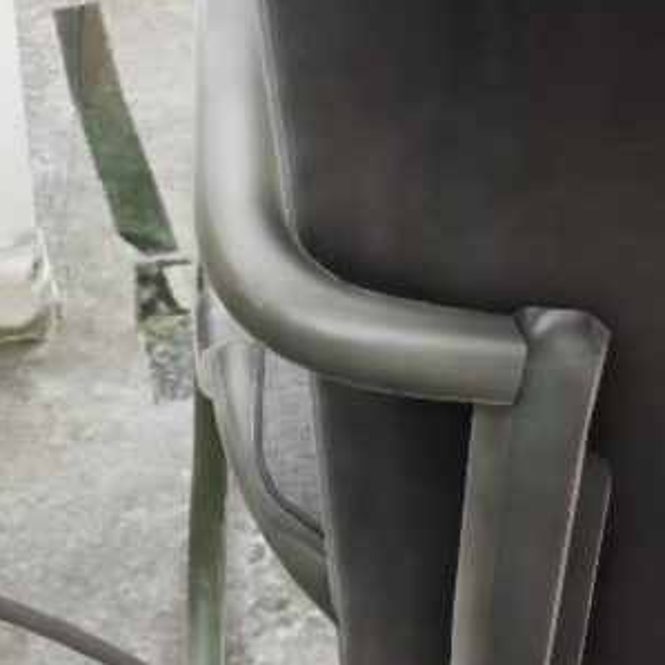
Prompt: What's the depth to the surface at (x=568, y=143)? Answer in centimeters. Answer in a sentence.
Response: The camera is 36.0 centimetres from the surface at (x=568, y=143).

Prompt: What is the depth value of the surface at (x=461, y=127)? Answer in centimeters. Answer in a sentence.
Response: It's about 36.1 centimetres away.

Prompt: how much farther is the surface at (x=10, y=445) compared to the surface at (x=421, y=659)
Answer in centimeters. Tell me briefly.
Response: Something like 68.8 centimetres.

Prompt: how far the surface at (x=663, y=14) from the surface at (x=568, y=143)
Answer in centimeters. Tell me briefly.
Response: Best guess: 5.1 centimetres.

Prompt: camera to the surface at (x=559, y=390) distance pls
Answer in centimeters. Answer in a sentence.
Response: It's roughly 45.1 centimetres from the lens.

